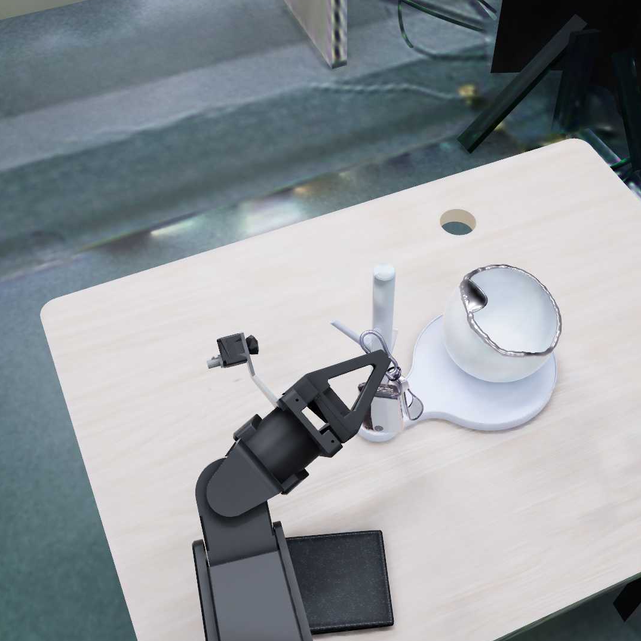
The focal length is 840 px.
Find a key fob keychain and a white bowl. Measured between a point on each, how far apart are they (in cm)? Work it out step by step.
Key fob keychain: pixel (395, 402), depth ~ 78.0 cm
White bowl: pixel (493, 315), depth ~ 100.7 cm
Gap across the image ~ 15.9 cm
Depth gap = 100.7 - 78.0 = 22.7 cm
Distance = sqrt(gap across the image**2 + depth gap**2) = sqrt(15.9**2 + 22.7**2) = 27.7 cm
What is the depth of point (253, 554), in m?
0.698
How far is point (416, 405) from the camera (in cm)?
84.6
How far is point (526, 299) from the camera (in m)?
0.994
